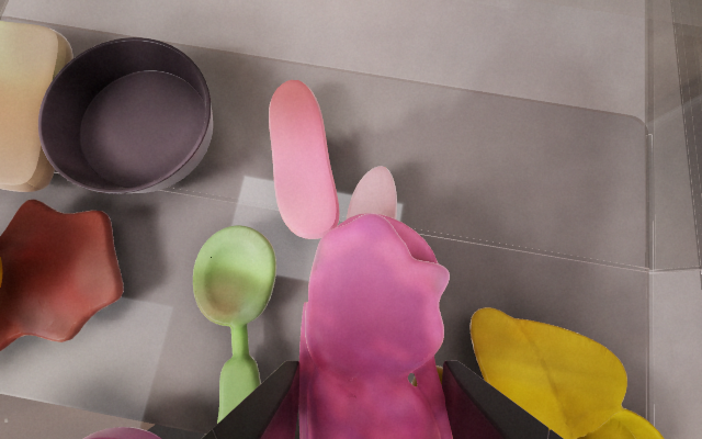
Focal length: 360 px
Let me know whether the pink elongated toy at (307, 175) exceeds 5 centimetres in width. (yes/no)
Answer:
no
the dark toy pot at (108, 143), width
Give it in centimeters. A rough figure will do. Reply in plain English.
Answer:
Just about 7 centimetres.
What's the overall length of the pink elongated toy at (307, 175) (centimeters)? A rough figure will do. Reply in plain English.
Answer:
Roughly 7 centimetres.
